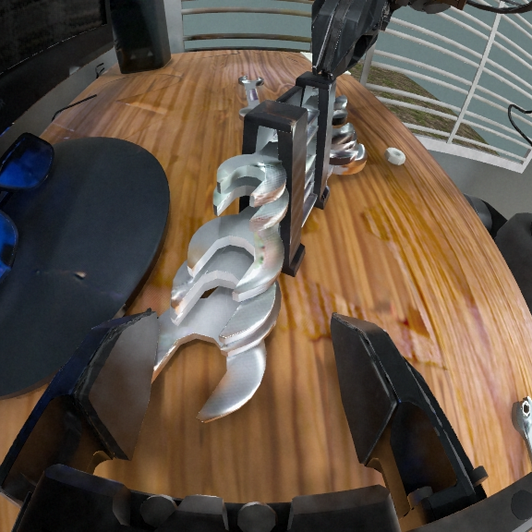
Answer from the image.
Query: Along the gripper's pointing direction, how far is the fingertip plane from the spot at pixel 49,242 in metres? Return JSON.
Result: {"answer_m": 0.028}
Query: Along the gripper's pointing direction, how far is the fingertip plane from the spot at pixel 103,231 in metres? Return JSON.
Result: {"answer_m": 0.036}
Query: Does aligning the hand with the spot at pixel 103,231 involve moving right? Return JSON.
Result: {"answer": false}
Query: I need to point straight at the spot at pixel 49,242. How much left/right, how much up/down in metres? Return JSON. Count right and down as positive.
Result: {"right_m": -0.100, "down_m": -0.022}
